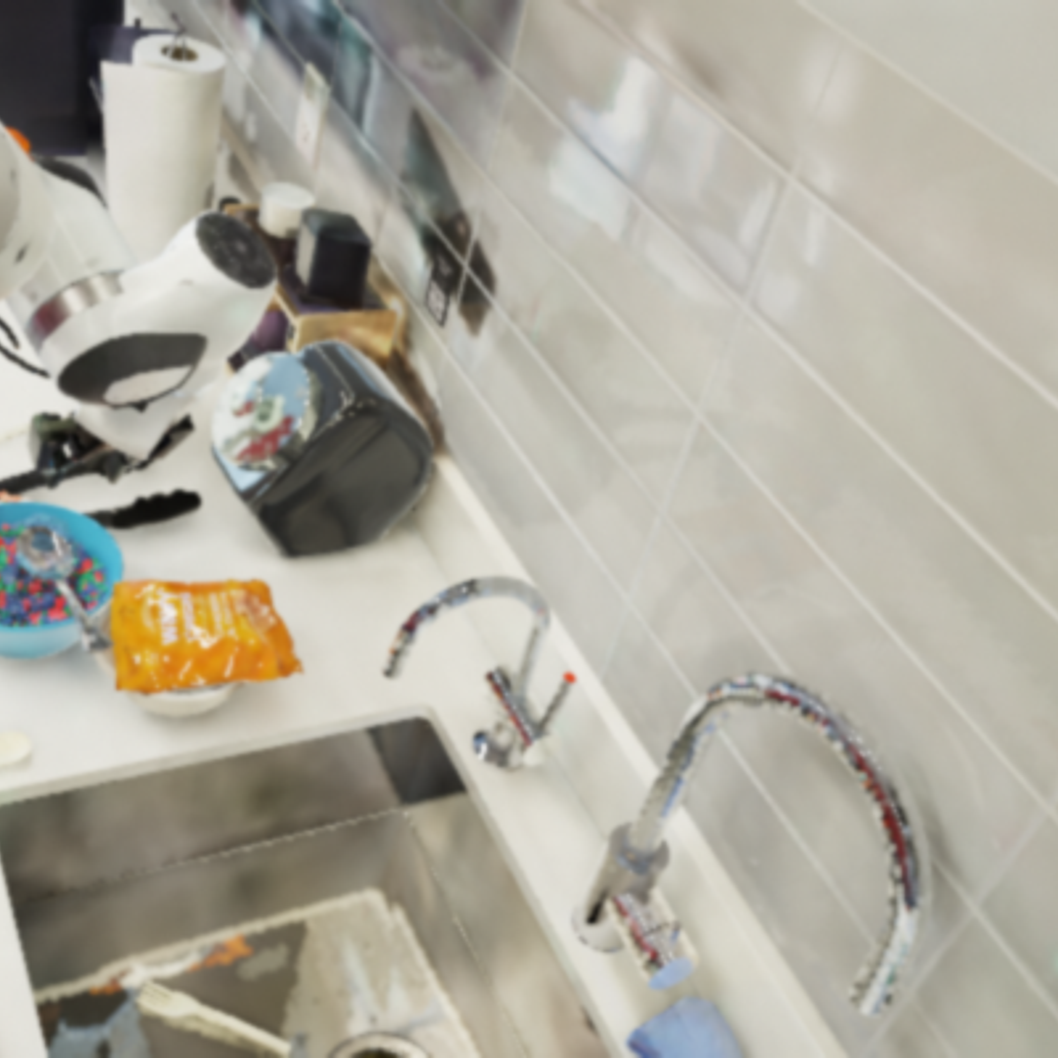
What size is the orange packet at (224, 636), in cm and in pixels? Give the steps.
Real size ~ 15.7 cm
Opposite edges: (111, 636), (290, 636)
Apparent size = 290 - 111 = 179 px
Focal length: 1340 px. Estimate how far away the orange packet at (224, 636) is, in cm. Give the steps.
Distance = focal length * real size / apparent size = 1340 * 15.7 / 179 = 117.5 cm
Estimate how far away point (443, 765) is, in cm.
131.9
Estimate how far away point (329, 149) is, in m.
1.639
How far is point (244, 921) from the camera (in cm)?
127.7
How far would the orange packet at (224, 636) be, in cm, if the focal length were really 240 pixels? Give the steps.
Distance = focal length * real size / apparent size = 240 * 15.7 / 179 = 21.1 cm
